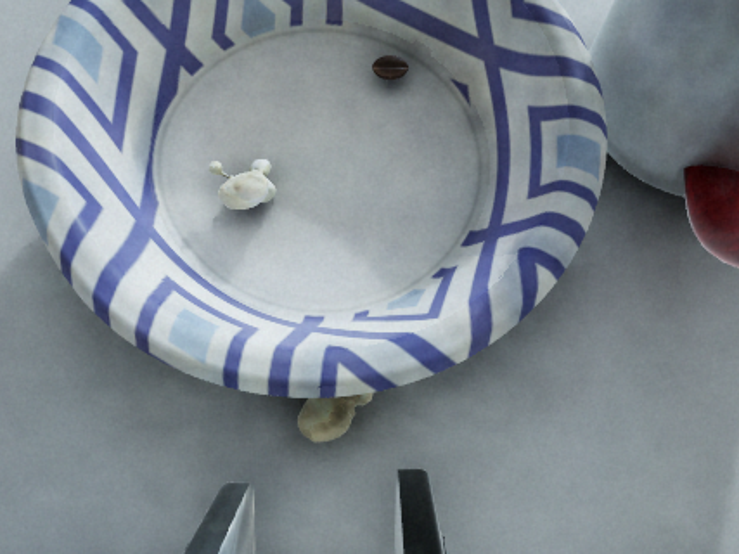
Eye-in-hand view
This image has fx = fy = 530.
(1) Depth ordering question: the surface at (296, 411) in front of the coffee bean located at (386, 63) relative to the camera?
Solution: Yes
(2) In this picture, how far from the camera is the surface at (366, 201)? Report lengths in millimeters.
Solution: Approx. 166 mm
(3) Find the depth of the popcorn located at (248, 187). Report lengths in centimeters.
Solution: Approx. 15.3 cm
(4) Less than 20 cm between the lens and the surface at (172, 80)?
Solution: Yes
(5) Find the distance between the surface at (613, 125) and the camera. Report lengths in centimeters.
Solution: Approx. 16.0 cm
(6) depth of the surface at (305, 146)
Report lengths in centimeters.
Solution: Approx. 17.2 cm
